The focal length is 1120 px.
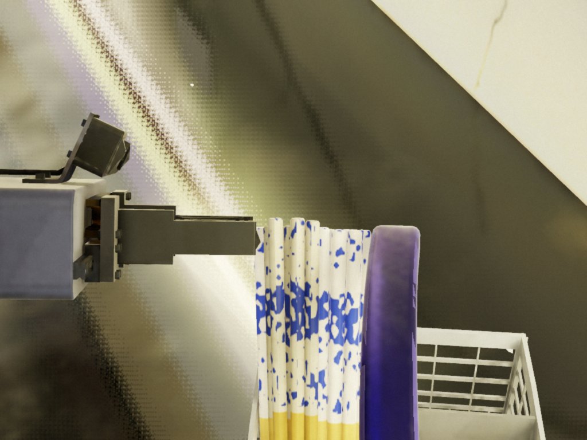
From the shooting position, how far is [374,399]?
428 mm

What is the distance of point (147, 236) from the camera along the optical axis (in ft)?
1.68

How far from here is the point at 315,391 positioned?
530 mm

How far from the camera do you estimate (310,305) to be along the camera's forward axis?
1.722 ft

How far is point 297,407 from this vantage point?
1.741ft

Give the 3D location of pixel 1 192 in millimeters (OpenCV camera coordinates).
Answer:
(-120, -11, 459)

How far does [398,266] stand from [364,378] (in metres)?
0.07

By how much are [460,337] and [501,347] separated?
0.074 feet

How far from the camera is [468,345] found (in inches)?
22.97

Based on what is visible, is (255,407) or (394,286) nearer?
(394,286)

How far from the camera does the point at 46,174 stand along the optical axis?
0.54 meters

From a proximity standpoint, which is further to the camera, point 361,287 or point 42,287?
point 361,287

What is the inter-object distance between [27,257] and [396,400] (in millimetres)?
161

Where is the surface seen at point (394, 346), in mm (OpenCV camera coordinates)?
(40, 51, 446)

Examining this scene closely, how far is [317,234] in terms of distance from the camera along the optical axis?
522mm

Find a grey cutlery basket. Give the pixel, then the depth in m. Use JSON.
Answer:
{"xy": [387, 363], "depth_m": 0.440}

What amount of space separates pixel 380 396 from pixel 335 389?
0.11 meters
